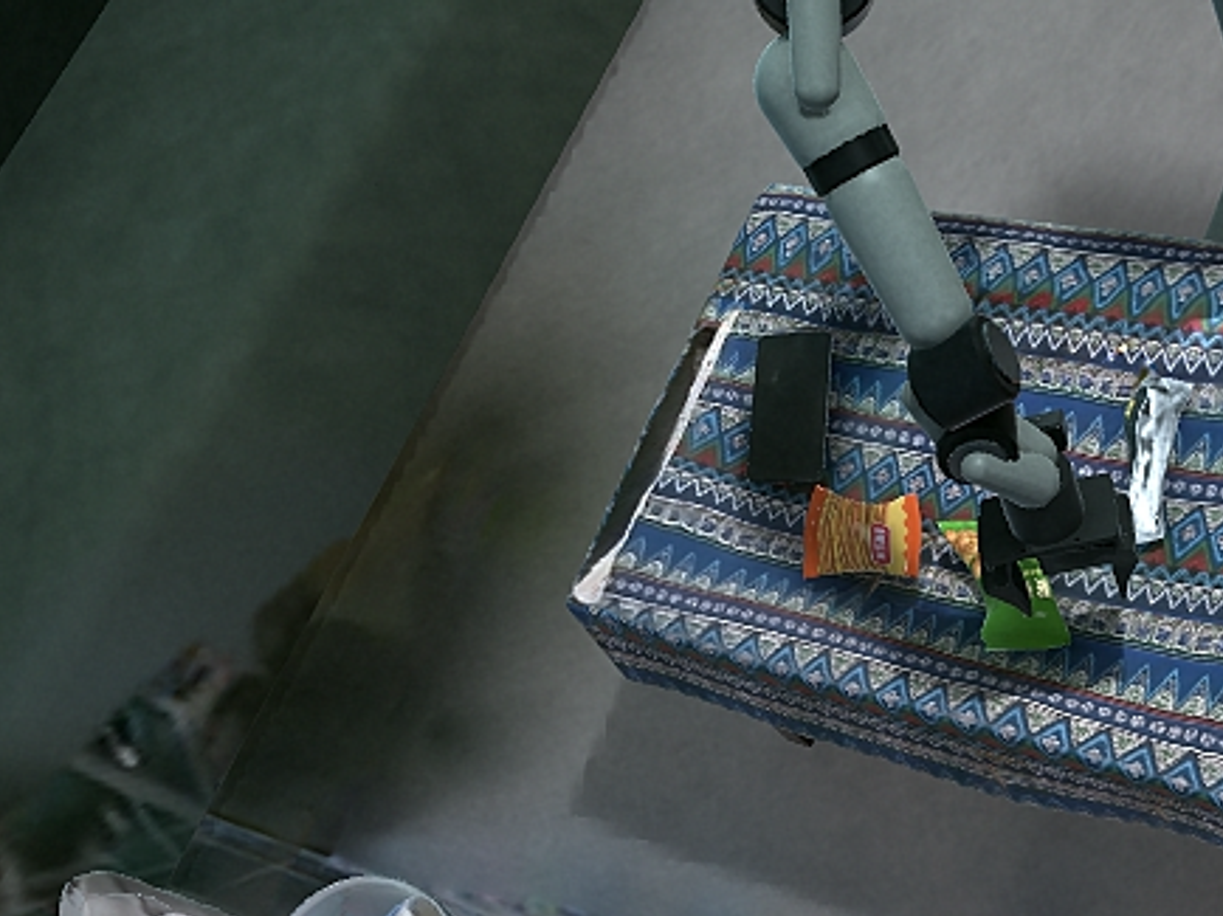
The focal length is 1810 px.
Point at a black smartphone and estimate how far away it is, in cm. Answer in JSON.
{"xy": [793, 438], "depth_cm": 168.9}
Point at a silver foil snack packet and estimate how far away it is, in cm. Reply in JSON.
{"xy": [1153, 446], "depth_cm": 152.4}
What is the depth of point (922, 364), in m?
1.219
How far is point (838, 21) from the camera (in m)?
1.162
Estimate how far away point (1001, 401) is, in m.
1.219
